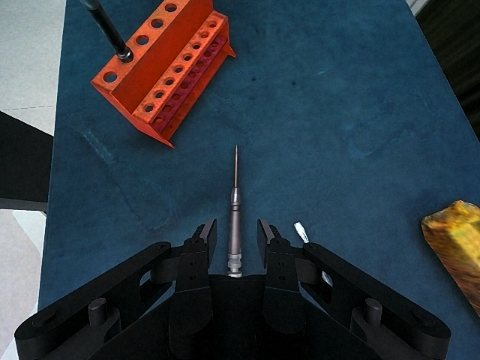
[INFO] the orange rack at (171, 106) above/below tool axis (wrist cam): Up by 0.127 metres.
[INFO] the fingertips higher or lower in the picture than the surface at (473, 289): Higher.
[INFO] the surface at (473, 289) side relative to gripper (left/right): Right.
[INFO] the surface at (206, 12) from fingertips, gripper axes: Left by 0.038 metres; up by 0.244 metres; forward by 0.113 metres.
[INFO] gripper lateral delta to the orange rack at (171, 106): Left by 0.085 metres.
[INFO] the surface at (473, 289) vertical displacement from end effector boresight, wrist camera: Down by 0.079 metres.
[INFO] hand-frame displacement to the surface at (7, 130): Left by 0.388 metres; up by 0.104 metres; forward by 0.171 metres.
